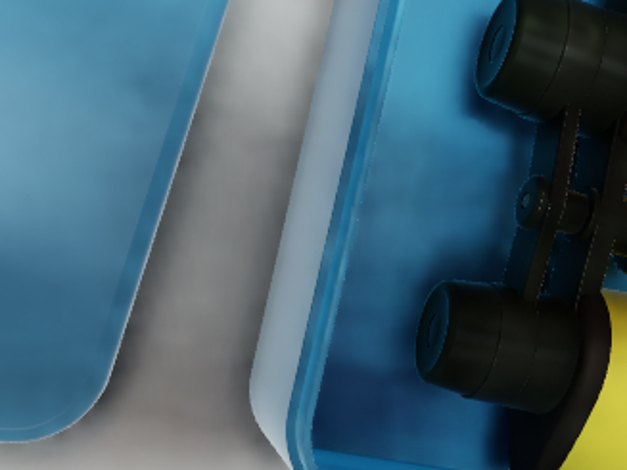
Looking through the camera, the spot at pixel (397, 281) is about 23 centimeters away.
The image puts the spot at pixel (196, 365) at a depth of 22 centimeters.
The spot at pixel (553, 8) has a depth from the camera of 21 centimeters.
